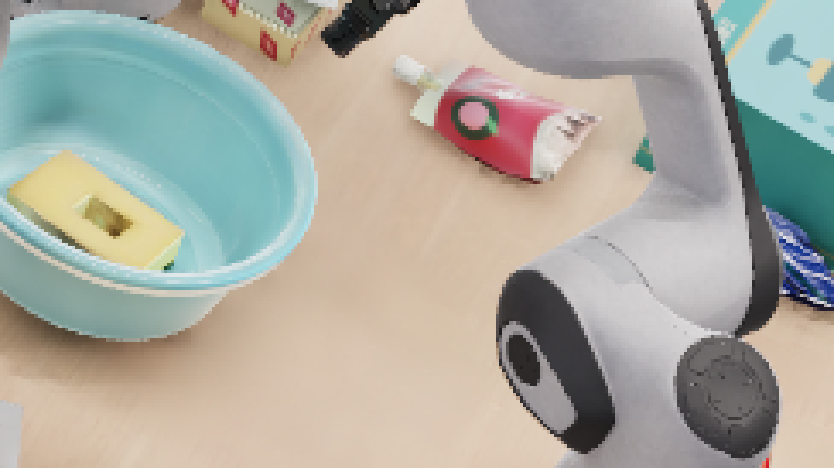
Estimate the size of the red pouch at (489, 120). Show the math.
True size ≈ 10.5 cm
Endpoints: (424, 93), (570, 154)
Size in pixels = √((570 - 424)² + (154 - 93)²) = 158 px
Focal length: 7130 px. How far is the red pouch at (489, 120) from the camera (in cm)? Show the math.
Distance from the camera = focal length · true size / size in pixels = 7130 · 10.5 / 158 = 473.8 cm
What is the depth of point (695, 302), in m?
4.102
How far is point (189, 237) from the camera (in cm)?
452.5
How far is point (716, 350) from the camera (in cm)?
404.1
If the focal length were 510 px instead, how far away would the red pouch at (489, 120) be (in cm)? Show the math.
Distance from the camera = focal length · true size / size in pixels = 510 · 10.5 / 158 = 33.9 cm
